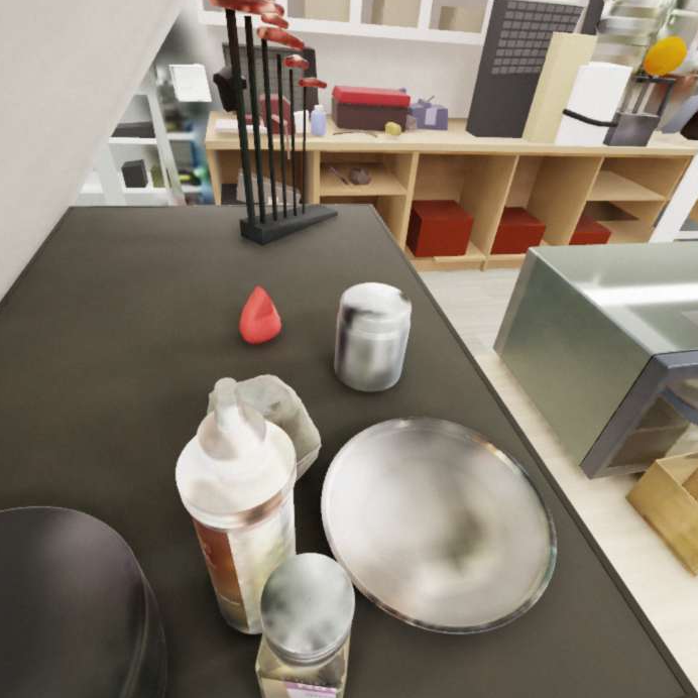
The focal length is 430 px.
Query: Between the silver can at pixel x=384, y=338 and the golden-brown box at pixel x=684, y=494, how far is it?
Result: Looks like 65.0 centimetres.
Query: Checking: how far is pixel x=327, y=626 from the shallow silver bowl at pixel x=416, y=511?
Result: Around 13.8 centimetres, point to point.
Query: From the camera, how far is pixel x=0, y=697?
Result: It's about 15.3 centimetres away.
Query: The shallow silver bowl at pixel x=416, y=511 and the silver can at pixel x=384, y=338: how much farther off is the second one?
Result: Something like 5.9 centimetres.
